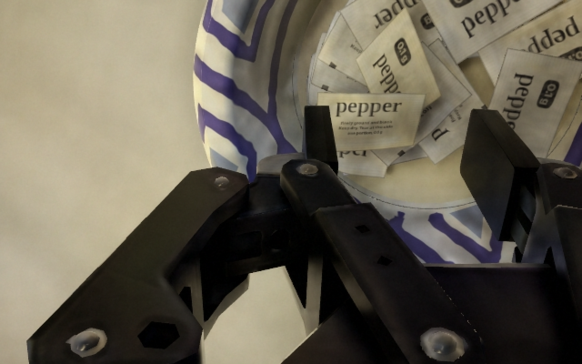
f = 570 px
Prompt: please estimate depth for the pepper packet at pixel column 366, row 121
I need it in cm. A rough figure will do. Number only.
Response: 19

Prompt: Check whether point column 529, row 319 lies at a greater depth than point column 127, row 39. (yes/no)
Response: No

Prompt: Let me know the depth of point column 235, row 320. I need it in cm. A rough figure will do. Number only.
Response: 24

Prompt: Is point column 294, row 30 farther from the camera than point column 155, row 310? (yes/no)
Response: Yes

